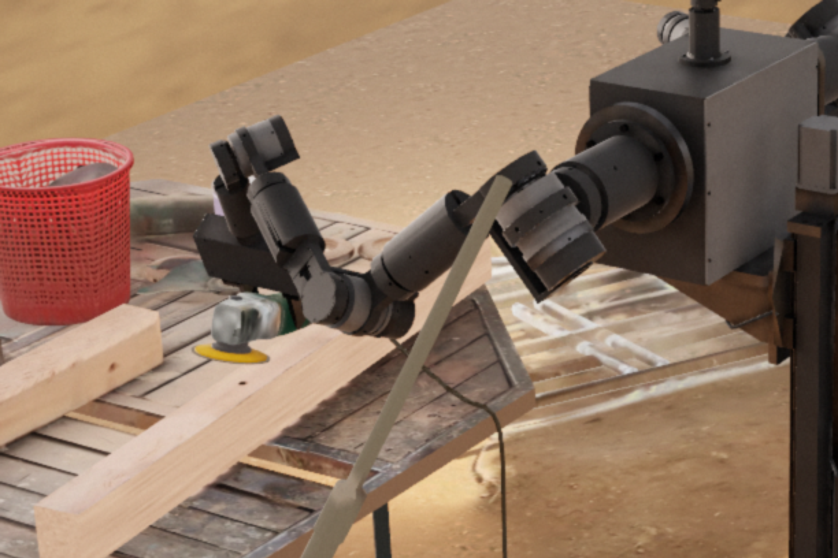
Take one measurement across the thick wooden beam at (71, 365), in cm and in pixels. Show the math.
Actual size ≈ 10.4 cm
Endpoints: (56, 338), (90, 400)
Size in pixels = √((90 − 56)² + (400 − 338)²) = 71 px
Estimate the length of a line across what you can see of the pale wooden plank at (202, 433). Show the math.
Actual size ≈ 10.6 cm
Endpoints: (182, 405), (228, 469)
Size in pixels = √((228 − 182)² + (469 − 405)²) = 79 px
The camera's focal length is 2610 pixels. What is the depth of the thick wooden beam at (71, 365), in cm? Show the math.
Distance from the camera = focal length × actual size / size in pixels = 2610 × 10.4 / 71 = 382.3 cm
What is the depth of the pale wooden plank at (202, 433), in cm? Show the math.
Distance from the camera = focal length × actual size / size in pixels = 2610 × 10.6 / 79 = 350.2 cm
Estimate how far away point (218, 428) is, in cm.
346.9
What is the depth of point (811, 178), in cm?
328.9
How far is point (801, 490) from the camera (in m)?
3.416
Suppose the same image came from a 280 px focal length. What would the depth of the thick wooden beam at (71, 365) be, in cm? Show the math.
Distance from the camera = focal length × actual size / size in pixels = 280 × 10.4 / 71 = 41.0 cm
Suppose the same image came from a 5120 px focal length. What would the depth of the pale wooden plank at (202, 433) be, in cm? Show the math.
Distance from the camera = focal length × actual size / size in pixels = 5120 × 10.6 / 79 = 687.0 cm
